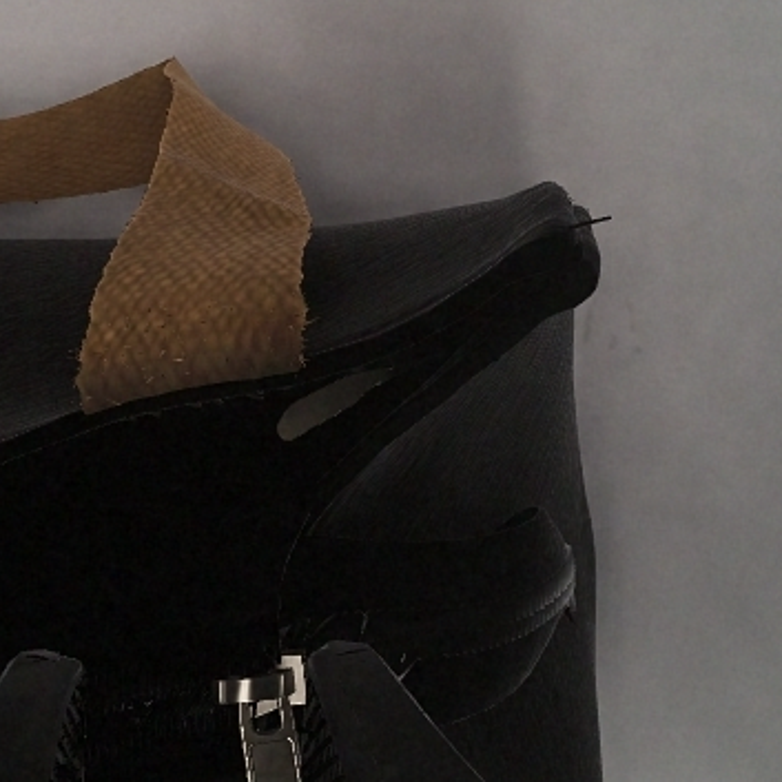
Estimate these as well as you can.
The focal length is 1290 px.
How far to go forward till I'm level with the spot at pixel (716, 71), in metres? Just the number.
0.225
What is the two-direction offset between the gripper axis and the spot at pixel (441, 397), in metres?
0.030 right, 0.019 up
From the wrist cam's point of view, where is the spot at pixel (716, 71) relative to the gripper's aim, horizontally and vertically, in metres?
0.136 right, 0.034 up
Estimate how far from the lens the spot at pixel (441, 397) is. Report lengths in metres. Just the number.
0.148
